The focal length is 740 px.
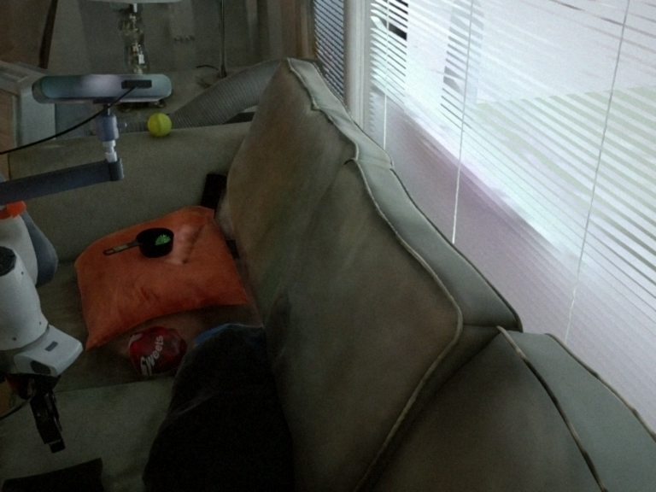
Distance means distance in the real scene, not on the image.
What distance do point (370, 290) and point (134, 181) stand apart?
106.1 centimetres

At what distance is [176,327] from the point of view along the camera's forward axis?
172.3cm

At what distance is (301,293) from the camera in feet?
4.338

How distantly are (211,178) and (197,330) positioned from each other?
0.467m

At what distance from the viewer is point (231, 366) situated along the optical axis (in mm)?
1378

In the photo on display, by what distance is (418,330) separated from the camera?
101.1 centimetres

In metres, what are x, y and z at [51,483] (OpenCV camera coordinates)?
(-0.465, 0.401, 1.241)

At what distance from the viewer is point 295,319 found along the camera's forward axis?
130.3 centimetres

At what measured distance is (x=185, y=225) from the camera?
1.853 metres

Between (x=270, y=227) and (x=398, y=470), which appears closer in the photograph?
(x=398, y=470)

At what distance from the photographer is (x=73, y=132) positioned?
7.462ft

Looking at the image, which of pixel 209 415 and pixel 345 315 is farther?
pixel 209 415

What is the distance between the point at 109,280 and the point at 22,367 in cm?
59.0

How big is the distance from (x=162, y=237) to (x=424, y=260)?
87.5 cm

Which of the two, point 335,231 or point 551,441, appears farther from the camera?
point 335,231

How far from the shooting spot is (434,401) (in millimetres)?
1006

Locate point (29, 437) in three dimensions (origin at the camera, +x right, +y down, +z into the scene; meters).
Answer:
(-0.558, 0.359, 1.378)
